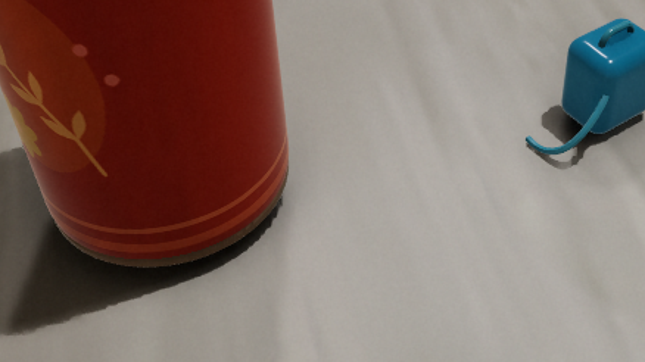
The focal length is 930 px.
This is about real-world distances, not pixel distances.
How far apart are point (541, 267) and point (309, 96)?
8.2 cm

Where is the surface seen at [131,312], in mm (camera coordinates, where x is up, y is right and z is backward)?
(-29, -41, -206)

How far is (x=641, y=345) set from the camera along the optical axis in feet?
0.616

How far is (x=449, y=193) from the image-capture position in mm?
222

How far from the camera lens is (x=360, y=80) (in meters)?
0.254

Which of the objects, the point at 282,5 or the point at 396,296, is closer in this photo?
the point at 396,296

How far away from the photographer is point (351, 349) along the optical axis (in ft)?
0.636

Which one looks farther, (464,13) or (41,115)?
(464,13)

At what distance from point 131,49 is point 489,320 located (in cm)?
9.2

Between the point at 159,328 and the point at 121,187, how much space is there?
0.034 metres

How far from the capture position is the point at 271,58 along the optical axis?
0.193m

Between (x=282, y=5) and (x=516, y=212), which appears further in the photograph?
(x=282, y=5)

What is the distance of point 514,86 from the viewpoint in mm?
247

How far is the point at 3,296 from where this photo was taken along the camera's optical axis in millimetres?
212

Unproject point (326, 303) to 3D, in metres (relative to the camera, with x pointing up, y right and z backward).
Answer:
(-0.027, 0.001, -0.203)

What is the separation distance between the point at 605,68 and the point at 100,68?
0.382 feet

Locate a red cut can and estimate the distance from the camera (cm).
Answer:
[168, 89], 17.3 cm

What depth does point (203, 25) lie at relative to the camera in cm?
16.8
